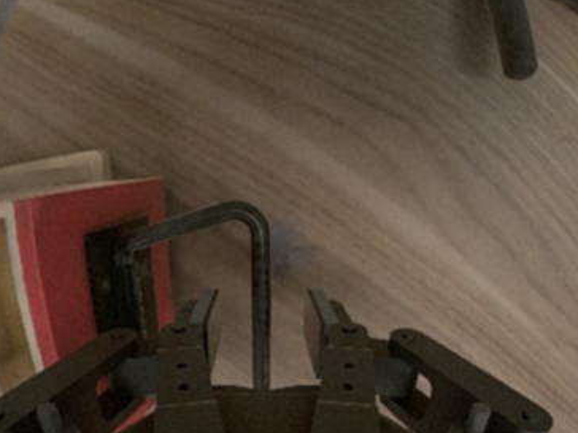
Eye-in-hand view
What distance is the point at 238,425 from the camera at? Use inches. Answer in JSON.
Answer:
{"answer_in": 2.6}
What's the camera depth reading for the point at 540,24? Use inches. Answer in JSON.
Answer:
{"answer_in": 5.6}
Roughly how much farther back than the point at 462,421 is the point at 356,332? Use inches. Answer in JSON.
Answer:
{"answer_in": 1.4}
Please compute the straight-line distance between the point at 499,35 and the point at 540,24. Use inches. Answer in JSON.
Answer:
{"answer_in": 1.9}
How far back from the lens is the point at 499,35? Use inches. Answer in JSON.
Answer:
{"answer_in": 5.0}
